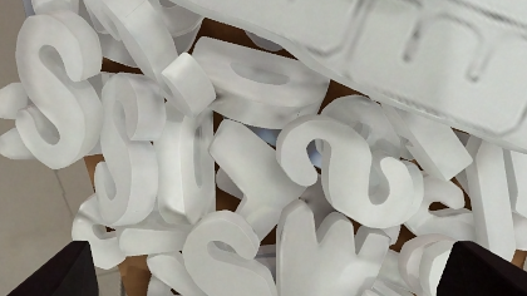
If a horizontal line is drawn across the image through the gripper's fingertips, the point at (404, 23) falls above it.
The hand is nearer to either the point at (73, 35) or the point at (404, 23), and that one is the point at (404, 23).
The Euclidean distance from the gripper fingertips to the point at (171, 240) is 15.5 cm.
